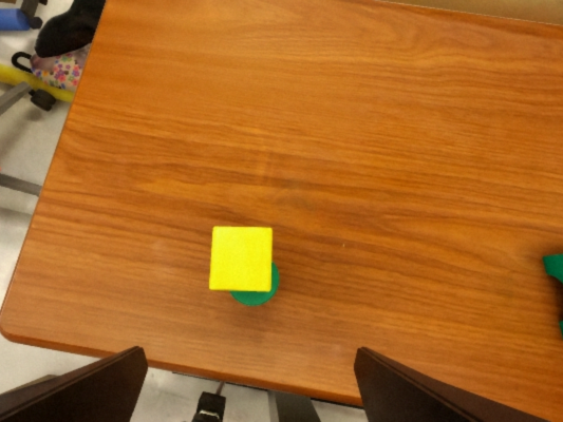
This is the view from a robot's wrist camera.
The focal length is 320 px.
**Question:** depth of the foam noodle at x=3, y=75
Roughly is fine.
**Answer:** It's roughly 101 cm from the lens.

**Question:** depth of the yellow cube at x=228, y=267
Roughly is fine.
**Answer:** It's roughly 15 cm from the lens.

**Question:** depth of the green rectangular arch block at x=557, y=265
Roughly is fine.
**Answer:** It's roughly 24 cm from the lens.

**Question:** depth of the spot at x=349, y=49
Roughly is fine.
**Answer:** It's roughly 29 cm from the lens.

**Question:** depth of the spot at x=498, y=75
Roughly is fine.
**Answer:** It's roughly 29 cm from the lens.

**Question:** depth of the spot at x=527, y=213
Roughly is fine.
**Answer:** It's roughly 26 cm from the lens.

